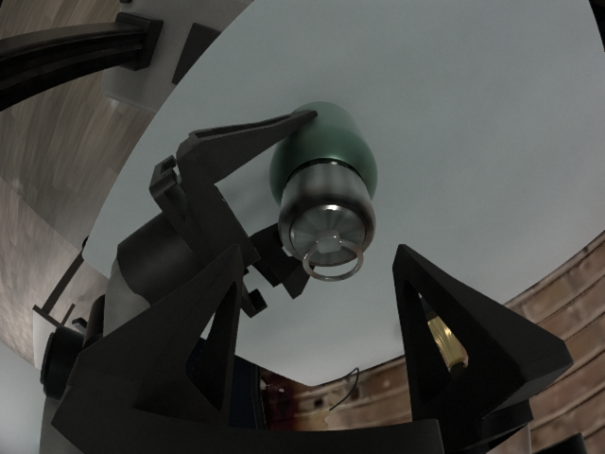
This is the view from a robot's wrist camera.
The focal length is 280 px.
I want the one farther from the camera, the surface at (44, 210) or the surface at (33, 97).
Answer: The surface at (44, 210), it's more distant.
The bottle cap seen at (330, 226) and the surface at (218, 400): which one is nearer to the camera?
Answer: The surface at (218, 400) is in front.
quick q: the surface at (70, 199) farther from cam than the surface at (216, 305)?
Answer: yes
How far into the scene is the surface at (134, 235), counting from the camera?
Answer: Somewhere near 14.5cm.
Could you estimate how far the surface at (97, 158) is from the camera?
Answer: 106.8cm.
